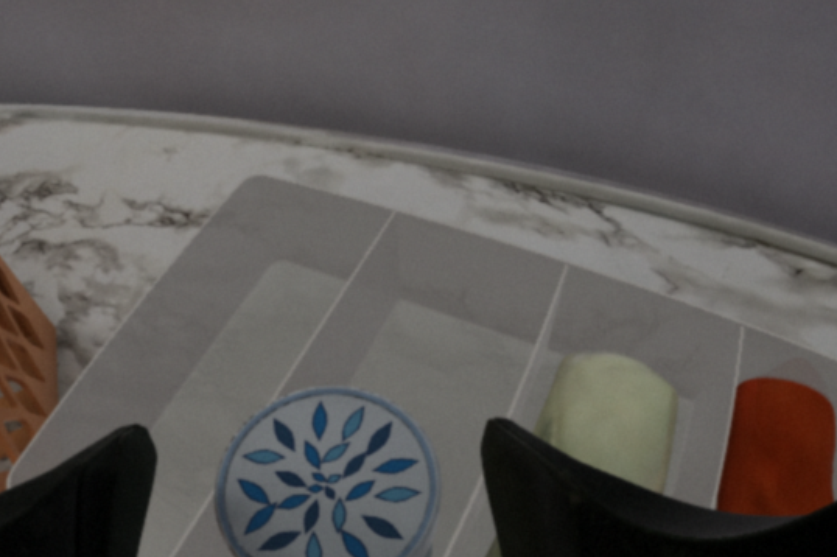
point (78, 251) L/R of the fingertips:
Left
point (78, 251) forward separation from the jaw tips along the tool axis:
186 millimetres
